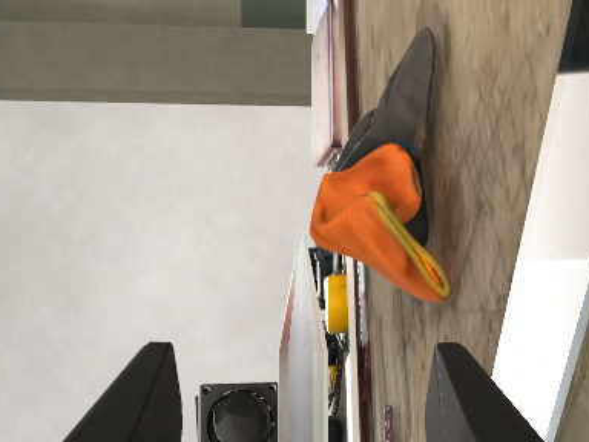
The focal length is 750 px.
distant one of pixel (424, 362), the long dark flat strip at (562, 214) = Pixel (424, 362)
distant one of pixel (335, 309), pixel (325, 241) = Pixel (335, 309)
distant one of pixel (355, 74), pixel (453, 247) = Pixel (355, 74)
distant one of pixel (460, 338), the long brown bar at (361, 355) = The long brown bar at (361, 355)
